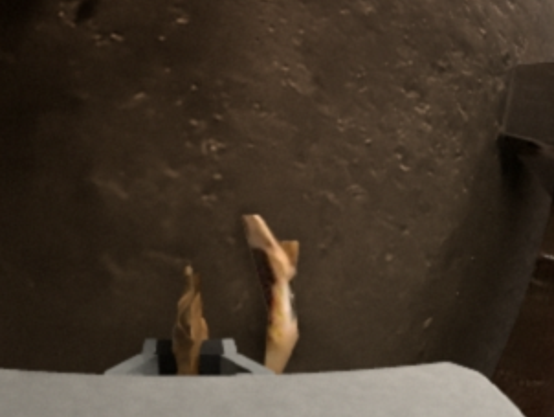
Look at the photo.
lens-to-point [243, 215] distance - 21.9 cm
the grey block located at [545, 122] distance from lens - 30.4 cm
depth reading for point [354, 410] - 9.7 cm
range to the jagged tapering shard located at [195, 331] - 14.1 cm
